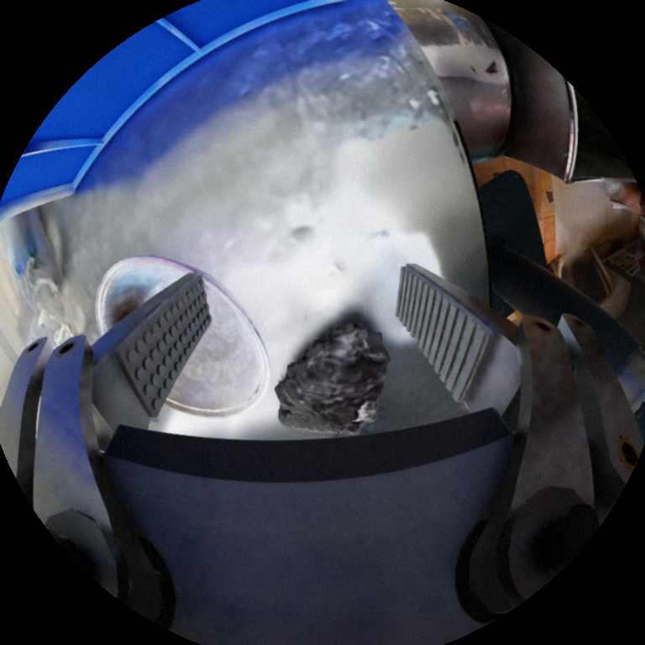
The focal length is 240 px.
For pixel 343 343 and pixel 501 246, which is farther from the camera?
pixel 501 246

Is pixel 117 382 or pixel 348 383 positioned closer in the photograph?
pixel 117 382

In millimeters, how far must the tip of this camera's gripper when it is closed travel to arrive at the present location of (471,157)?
339

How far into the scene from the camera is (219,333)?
22.4cm

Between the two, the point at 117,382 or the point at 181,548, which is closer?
the point at 181,548

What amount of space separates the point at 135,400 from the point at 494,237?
0.88 meters

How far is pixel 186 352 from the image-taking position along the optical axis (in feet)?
0.23

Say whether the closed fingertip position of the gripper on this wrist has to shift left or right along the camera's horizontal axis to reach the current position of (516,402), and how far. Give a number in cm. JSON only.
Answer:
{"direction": "right", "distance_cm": 5.0}

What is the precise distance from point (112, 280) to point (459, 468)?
22.4 cm

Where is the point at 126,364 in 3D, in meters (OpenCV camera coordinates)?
(-0.044, 0.009, 0.040)

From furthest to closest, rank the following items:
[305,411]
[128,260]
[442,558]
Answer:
[305,411] > [128,260] > [442,558]

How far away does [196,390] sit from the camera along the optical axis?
0.23m

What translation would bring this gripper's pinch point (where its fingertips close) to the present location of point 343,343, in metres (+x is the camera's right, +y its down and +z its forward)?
(0.026, 0.034, 0.095)

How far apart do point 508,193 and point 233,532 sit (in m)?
0.90

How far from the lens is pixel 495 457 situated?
0.02 meters

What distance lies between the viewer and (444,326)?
0.06 m

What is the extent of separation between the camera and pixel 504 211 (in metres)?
0.55

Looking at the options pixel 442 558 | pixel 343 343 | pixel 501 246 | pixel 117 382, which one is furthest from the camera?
pixel 501 246

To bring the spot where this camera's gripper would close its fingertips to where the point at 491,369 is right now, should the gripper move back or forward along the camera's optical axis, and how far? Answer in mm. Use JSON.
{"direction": "back", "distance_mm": 58}

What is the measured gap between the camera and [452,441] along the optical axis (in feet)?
0.07

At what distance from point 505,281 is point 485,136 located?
46.9 cm

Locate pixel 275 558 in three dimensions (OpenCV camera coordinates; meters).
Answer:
(-0.004, 0.019, 0.012)

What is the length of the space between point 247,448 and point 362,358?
0.18 meters

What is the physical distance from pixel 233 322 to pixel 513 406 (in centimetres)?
21.8

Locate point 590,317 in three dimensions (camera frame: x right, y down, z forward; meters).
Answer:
(0.535, -0.009, 0.252)

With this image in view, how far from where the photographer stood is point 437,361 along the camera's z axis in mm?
65

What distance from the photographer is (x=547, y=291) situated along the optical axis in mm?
375
